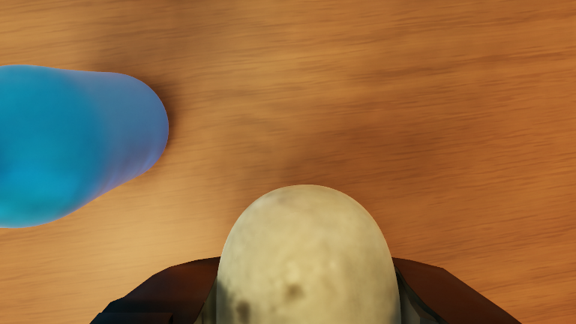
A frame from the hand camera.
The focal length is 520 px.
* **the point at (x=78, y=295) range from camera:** 0.17 metres.
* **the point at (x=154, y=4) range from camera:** 0.16 metres.
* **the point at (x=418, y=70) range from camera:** 0.16 metres.
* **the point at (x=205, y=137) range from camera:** 0.16 metres.
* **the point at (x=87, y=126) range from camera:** 0.10 metres.
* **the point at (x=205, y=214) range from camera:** 0.17 metres.
